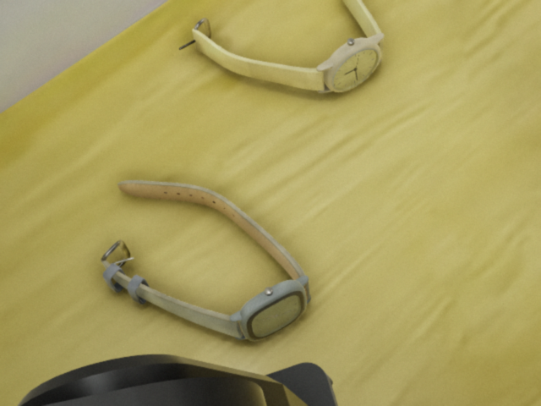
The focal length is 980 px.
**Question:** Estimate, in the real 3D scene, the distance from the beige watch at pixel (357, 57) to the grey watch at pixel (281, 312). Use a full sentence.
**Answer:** In the real scene, the beige watch at pixel (357, 57) and the grey watch at pixel (281, 312) are separated by 131 mm, point to point.

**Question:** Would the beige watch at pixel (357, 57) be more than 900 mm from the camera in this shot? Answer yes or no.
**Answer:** no

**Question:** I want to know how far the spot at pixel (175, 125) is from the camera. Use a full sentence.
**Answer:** The spot at pixel (175, 125) sits 492 mm from the camera.

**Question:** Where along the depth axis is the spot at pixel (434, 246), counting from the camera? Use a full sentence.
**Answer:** The spot at pixel (434, 246) lies at roughly 460 mm from the camera.

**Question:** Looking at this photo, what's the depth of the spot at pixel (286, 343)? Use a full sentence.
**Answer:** From the lens, the spot at pixel (286, 343) is about 445 mm away.

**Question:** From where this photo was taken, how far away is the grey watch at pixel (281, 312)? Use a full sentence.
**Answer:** In camera coordinates, the grey watch at pixel (281, 312) has a depth of 431 mm.

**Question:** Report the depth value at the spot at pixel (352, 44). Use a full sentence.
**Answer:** The distance between the lens and the spot at pixel (352, 44) is 468 mm.

